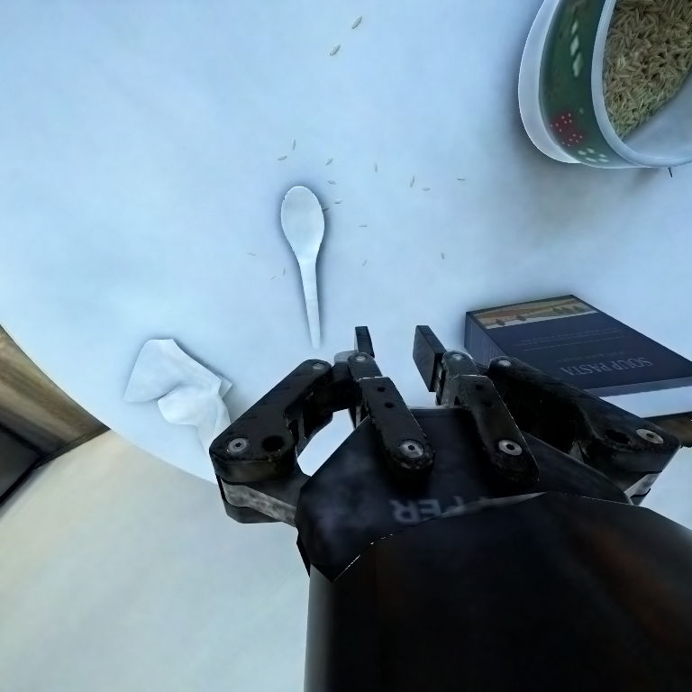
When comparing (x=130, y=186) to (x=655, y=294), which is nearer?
(x=130, y=186)

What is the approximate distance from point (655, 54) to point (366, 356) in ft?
0.885

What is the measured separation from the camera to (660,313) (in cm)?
31.3

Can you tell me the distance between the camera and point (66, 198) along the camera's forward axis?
22.7 cm

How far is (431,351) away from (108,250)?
274mm

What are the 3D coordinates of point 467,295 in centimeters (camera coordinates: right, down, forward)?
(11.8, -5.0, 28.9)

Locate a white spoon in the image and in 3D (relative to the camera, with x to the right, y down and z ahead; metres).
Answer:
[306,209], at (-0.031, -0.109, 0.236)

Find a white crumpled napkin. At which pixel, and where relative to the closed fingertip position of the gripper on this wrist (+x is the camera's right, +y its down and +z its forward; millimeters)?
[174, 367], offset (-201, 25, 129)

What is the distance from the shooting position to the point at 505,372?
0.392ft

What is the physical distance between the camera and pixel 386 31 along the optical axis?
0.191 metres

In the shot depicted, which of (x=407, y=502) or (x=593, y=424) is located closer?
(x=407, y=502)

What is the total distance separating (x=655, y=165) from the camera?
0.522 ft

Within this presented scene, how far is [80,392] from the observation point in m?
0.319

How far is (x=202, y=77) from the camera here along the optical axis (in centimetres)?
19.7

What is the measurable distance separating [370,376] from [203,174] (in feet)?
0.705

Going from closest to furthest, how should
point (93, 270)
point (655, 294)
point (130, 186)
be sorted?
point (130, 186)
point (93, 270)
point (655, 294)

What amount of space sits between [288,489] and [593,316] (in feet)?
0.981

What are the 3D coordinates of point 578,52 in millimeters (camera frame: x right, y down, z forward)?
(112, -141, 143)

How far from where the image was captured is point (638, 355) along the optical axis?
21.1cm
